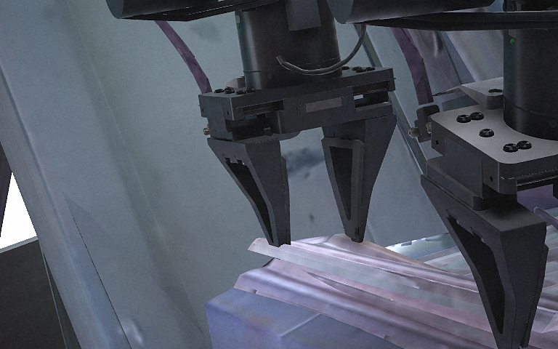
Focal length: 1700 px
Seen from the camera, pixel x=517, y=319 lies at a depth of 69.7 cm.
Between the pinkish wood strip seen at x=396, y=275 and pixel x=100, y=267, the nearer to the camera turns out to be the pinkish wood strip seen at x=396, y=275.
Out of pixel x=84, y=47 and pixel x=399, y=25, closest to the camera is pixel x=399, y=25.
